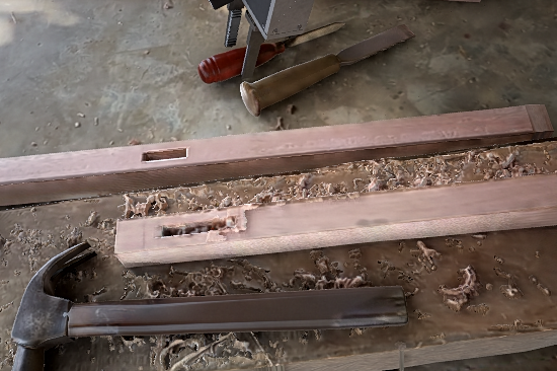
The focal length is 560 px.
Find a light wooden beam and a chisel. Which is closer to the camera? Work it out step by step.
Light wooden beam: at (471, 208), depth ≈ 43.7 cm
Chisel: at (235, 58), depth ≈ 66.1 cm
Compare the depths: 43.7 < 66.1
Closer: light wooden beam
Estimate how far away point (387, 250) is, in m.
0.464
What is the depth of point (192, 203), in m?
0.501
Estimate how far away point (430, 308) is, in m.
0.439
